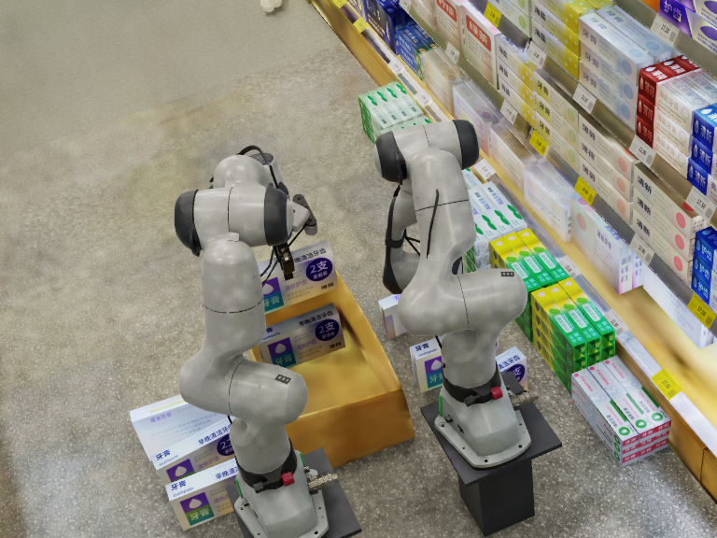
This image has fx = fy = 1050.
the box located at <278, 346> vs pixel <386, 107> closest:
The box located at <278, 346>.
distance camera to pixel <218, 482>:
249 centimeters.
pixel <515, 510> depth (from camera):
239 centimeters.
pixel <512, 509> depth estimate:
238 centimeters.
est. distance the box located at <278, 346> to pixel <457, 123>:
96 centimeters.
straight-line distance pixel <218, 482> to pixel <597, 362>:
98 centimeters.
